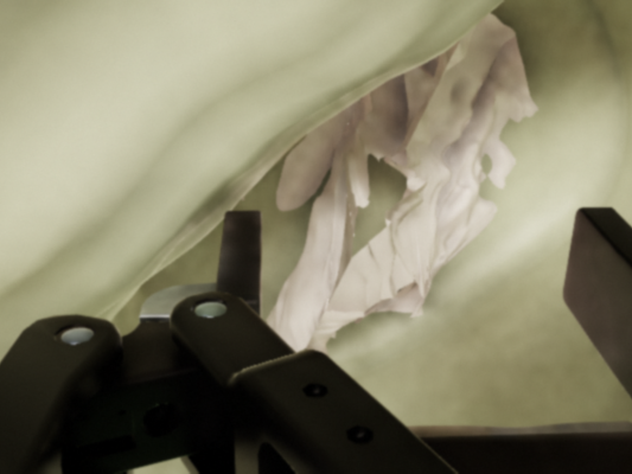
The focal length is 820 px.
(1) How far off is the paper towel near x=412, y=123 from whoever took this picture, in centimeters? Use a full sentence.
Solution: The range from the camera to the paper towel near x=412, y=123 is 23.2 cm.
(2) Does point x=334, y=314 appear closer to the camera than point x=13, y=434 in this picture? (Y/N)
Solution: N
(3) Camera distance of point x=344, y=399, in centimeters? Use a full sentence.
Solution: From where the picture was taken, point x=344, y=399 is about 9.0 cm away.
